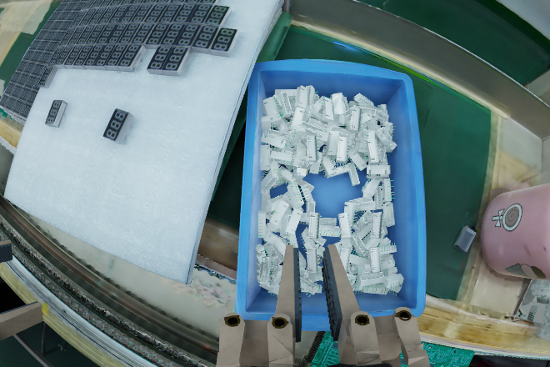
left/right distance from the fingertips to the pink water bottle at pixel (520, 218)
(in millimetres) Use a full sentence.
To line the gripper up with the pink water bottle at pixel (520, 218), it needs to move 184 mm to the right.
left/right distance from the fingertips to the white foam sheet at pixel (147, 193)
(in millimetres) Use a full sentence.
To line the gripper up with the white foam sheet at pixel (147, 193), it needs to move 107 mm to the left.
left/right distance from the fingertips to the surface at (401, 75)
(in millimetres) Use a full sentence.
To line the gripper up with the surface at (401, 75), it needs to move 79 mm to the right.
left/right distance from the fingertips to the surface at (173, 365)
(in millimetres) Use a full sentence.
To line the gripper up with the surface at (173, 365), it needs to move 133 mm to the left.
left/right distance from the fingertips to the surface at (480, 291)
(in millimetres) Use a full sentence.
To line the gripper up with the surface at (480, 291), it needs to move 190 mm to the right.
Vertically, in the tool's frame, how far is it from the tool tip's line to the white foam sheet at pixel (147, 193) (millimetres)? Use a full sentence.
Seen from the wrist camera, the white foam sheet at pixel (147, 193) sits off the gripper axis vertically, at 33 mm up.
How far forward of the tool tip is the white foam sheet at pixel (147, 193), along the tool axis (millimetres)? Use a full sentence.
The remaining forward travel before the fingers are even with the white foam sheet at pixel (147, 193) is 23 mm.
